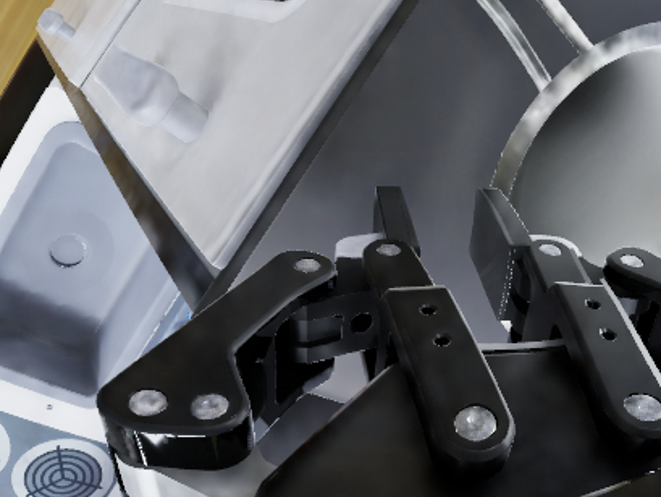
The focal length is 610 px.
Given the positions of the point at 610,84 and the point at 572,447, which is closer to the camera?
the point at 572,447

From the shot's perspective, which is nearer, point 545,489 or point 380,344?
point 545,489

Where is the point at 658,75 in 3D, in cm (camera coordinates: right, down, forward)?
(11.3, -5.7, 18.1)

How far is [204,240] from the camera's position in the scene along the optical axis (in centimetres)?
17.2

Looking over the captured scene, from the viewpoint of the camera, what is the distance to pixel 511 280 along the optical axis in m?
0.140

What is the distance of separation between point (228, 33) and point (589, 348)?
0.191m

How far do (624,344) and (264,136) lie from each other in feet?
0.384

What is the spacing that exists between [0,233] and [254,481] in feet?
1.533

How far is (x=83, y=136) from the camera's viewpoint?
46.7 centimetres

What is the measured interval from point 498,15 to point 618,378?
0.105 m

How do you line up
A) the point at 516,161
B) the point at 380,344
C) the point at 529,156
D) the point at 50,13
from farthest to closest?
the point at 50,13
the point at 529,156
the point at 516,161
the point at 380,344

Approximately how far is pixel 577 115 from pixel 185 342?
0.494 feet

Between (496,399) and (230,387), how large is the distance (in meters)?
0.038

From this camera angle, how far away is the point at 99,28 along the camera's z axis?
1.317 ft

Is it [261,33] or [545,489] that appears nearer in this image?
[545,489]

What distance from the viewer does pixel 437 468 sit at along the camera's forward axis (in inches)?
2.90

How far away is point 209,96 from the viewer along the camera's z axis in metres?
0.214

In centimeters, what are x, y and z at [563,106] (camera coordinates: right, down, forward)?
(7.7, -4.5, 18.5)

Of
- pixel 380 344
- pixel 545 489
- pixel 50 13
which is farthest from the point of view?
pixel 50 13

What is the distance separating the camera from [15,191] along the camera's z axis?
0.455 metres

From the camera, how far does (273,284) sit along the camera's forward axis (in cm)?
11.4

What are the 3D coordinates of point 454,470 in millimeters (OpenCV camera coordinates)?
(16, 28, 71)

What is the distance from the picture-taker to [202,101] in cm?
21.6
